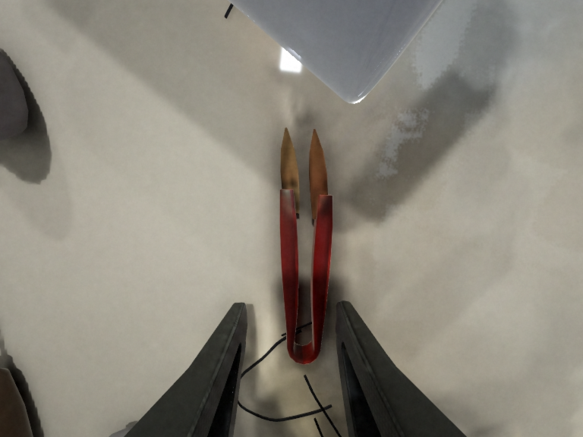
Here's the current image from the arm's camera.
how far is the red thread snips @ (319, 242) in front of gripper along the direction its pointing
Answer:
around 0.5 inches
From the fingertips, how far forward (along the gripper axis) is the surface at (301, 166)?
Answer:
around 1.5 inches
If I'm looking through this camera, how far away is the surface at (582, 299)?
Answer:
around 4.3 inches
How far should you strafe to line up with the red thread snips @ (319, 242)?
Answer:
right: 0.5 inches
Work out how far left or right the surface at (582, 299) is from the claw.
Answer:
right: 5.6 inches
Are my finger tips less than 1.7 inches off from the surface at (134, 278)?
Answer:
no
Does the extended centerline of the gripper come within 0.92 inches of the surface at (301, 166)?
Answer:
no
